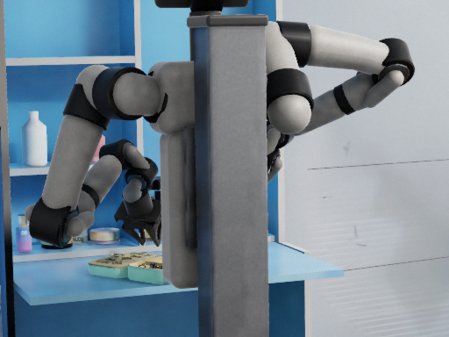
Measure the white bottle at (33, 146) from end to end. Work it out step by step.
Real size ≈ 12.7 cm
Endpoints: (32, 111), (35, 166)
Size in pixels = √((35 - 32)² + (166 - 111)²) = 55 px
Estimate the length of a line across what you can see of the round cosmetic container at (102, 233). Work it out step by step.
Real size ≈ 7.1 cm
Endpoints: (90, 233), (120, 233)
Size in pixels = 120 - 90 = 30 px
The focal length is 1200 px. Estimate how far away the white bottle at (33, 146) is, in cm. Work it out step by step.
Depth = focal length × real size / size in pixels = 1200 × 12.7 / 55 = 277.1 cm
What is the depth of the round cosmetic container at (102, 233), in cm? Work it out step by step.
Depth = focal length × real size / size in pixels = 1200 × 7.1 / 30 = 284.0 cm
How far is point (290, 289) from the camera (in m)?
2.90
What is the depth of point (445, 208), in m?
3.34
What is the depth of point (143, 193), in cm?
253.2
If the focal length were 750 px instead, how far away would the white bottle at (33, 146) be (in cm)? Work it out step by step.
Depth = focal length × real size / size in pixels = 750 × 12.7 / 55 = 173.2 cm
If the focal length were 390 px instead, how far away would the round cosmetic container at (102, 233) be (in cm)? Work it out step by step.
Depth = focal length × real size / size in pixels = 390 × 7.1 / 30 = 92.3 cm
